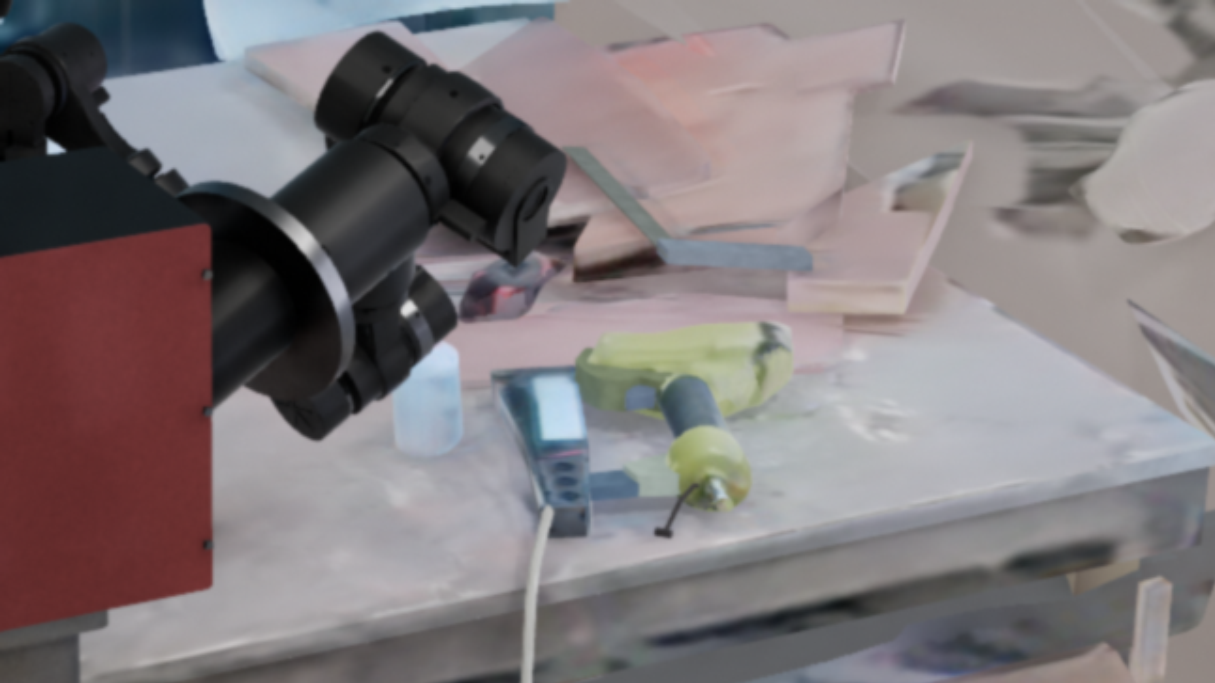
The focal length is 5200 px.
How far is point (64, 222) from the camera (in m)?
3.414
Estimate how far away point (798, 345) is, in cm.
457.6
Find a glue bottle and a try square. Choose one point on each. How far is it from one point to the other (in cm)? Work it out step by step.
Glue bottle: pixel (439, 411), depth ≈ 431.3 cm
Try square: pixel (762, 260), depth ≈ 462.4 cm
Difference across the image ≈ 30.6 cm
Depth difference = 462.4 - 431.3 = 31.1 cm
Straight-line distance = sqrt(difference across the image^2 + depth difference^2) = sqrt(30.6^2 + 31.1^2) = 43.6 cm
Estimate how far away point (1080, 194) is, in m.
4.854
